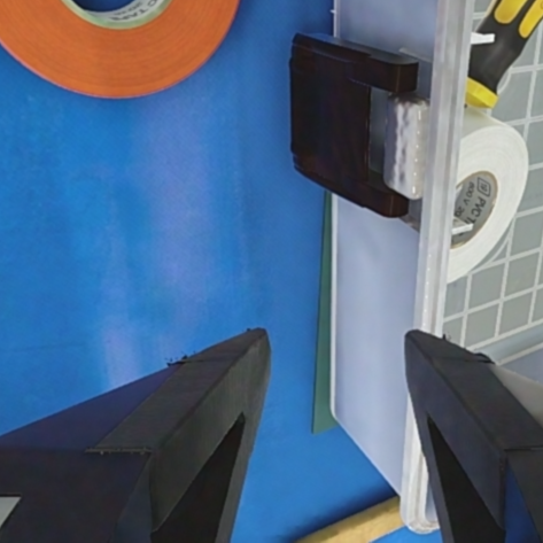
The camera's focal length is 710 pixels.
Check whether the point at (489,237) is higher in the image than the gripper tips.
yes
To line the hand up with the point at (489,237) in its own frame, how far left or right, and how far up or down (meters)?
right: 0.064m, then down: 0.041m
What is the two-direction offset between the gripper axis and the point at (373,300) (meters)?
right: 0.012m, then down: 0.042m
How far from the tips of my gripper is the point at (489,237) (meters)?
0.160m
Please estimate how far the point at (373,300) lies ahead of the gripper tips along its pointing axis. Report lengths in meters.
0.089m
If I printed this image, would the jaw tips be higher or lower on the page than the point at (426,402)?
higher
